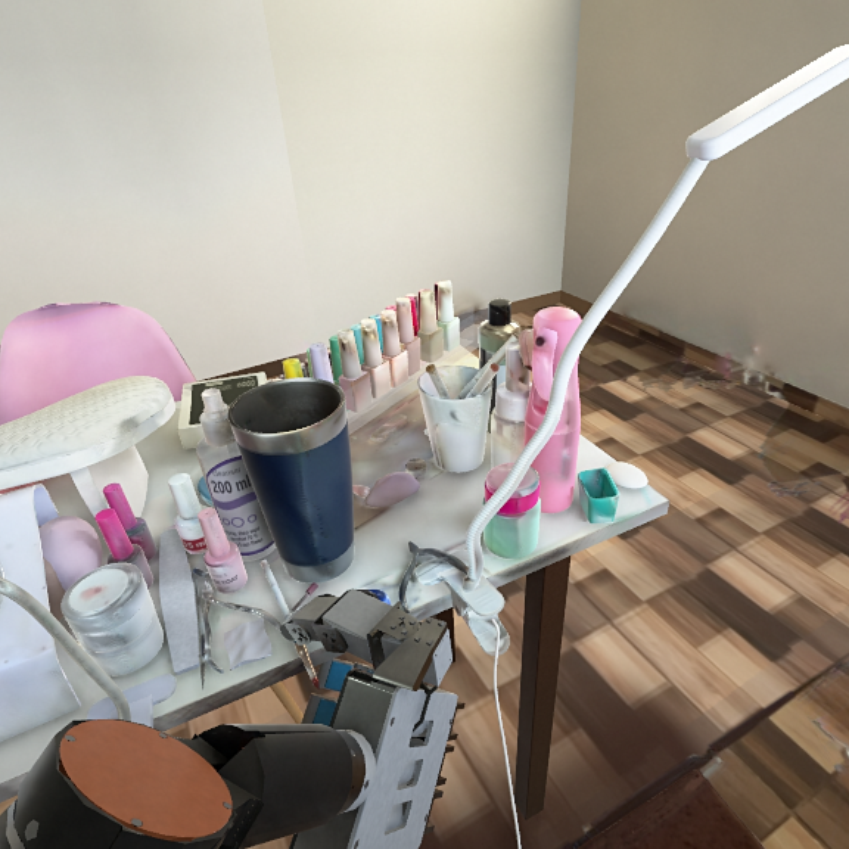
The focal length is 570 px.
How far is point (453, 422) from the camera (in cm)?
60.7
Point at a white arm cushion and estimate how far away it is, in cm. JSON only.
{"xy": [130, 410], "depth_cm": 56.3}
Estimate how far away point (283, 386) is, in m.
0.492
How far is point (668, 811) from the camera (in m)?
1.038
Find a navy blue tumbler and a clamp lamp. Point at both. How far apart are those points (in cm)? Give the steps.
Navy blue tumbler: pixel (310, 432), depth ≈ 42.5 cm
Clamp lamp: pixel (786, 100), depth ≈ 39.2 cm
Gap in the image plane ≈ 40.4 cm
Depth gap = 42.5 − 39.2 = 3.3 cm
Straight-line distance = √(gap in the image plane² + depth gap²) = √(40.4² + 3.3²) = 40.5 cm
